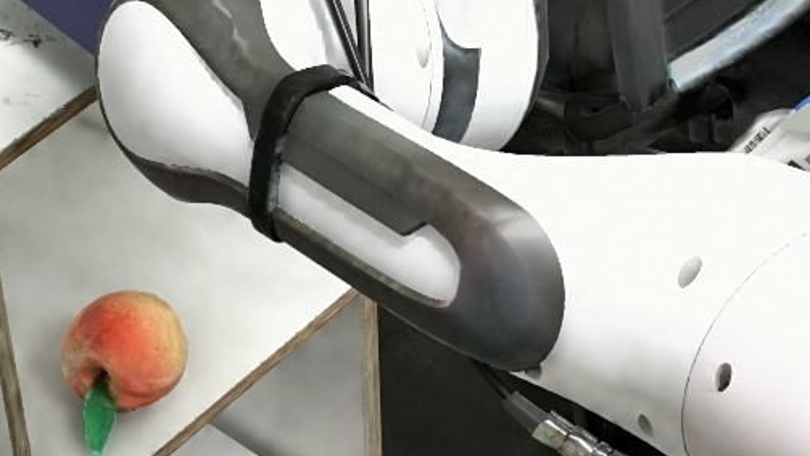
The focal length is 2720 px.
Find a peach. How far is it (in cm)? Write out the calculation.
Position in the image: (123, 368)
Edges: (77, 394), (172, 309)
Span in pixels = √((172 - 77)² + (394 - 309)²) = 127 px
True span ≈ 7.7 cm
Distance from the camera = focal length · true span / span in pixels = 2720 · 7.7 / 127 = 164.9 cm
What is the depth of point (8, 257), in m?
1.774
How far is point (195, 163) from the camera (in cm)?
102.3
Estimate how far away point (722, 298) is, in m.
0.878
